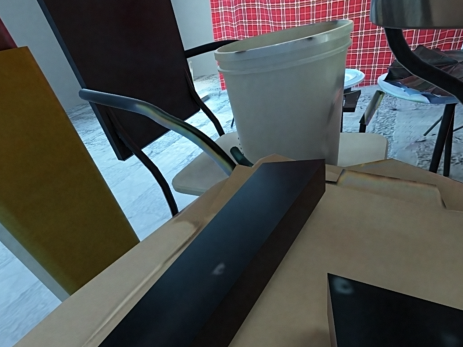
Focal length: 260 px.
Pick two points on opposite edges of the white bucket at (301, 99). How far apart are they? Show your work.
True size: about 19.7 cm
Edges: (226, 90), (343, 92)
Apparent size = sqrt((343 - 226)^2 + (92 - 90)^2) = 117 px
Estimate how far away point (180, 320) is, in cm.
11.7
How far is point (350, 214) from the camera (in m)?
0.218
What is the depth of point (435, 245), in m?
0.181
